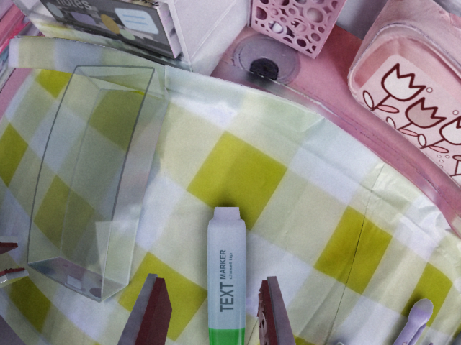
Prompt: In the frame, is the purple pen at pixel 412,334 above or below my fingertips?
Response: below

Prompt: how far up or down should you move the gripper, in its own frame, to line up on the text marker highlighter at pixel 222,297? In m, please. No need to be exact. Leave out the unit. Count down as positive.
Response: 0.05

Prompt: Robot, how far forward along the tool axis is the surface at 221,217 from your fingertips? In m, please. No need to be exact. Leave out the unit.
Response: 0.07

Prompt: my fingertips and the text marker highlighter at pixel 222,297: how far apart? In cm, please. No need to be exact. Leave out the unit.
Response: 7

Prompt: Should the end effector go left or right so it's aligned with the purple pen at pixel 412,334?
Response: right

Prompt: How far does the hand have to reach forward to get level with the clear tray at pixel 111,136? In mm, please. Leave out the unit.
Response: 111

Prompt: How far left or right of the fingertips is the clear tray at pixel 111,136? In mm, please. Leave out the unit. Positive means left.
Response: 89

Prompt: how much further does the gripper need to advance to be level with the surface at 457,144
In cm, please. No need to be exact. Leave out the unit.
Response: 5

